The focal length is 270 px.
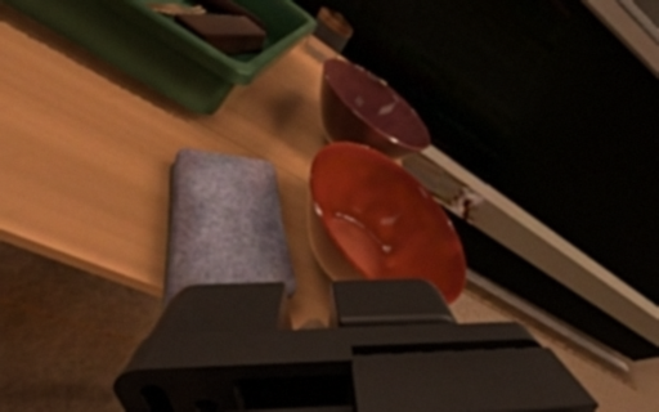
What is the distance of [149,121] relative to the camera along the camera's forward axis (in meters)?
0.21

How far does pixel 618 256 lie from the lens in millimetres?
1002

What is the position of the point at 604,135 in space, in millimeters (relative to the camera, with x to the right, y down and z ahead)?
(759, -194, 736)

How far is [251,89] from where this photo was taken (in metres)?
0.31

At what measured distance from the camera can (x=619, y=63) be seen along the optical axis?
62.8cm

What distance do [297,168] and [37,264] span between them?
53.6cm

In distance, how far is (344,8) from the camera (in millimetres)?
646

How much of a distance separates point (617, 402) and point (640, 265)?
0.72 meters

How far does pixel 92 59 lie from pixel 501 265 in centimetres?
135.9

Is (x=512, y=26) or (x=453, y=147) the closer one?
(x=512, y=26)

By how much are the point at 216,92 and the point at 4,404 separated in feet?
1.73

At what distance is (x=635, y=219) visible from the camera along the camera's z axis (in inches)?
34.99

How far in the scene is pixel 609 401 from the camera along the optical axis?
1.20m

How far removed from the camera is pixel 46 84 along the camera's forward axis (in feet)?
0.59

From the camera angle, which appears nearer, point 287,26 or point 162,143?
point 162,143

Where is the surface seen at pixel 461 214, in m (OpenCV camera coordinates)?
(0.424, 0.027, 0.856)

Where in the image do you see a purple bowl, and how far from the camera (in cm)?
(367, 108), 38.2 cm

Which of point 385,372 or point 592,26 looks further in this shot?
point 592,26
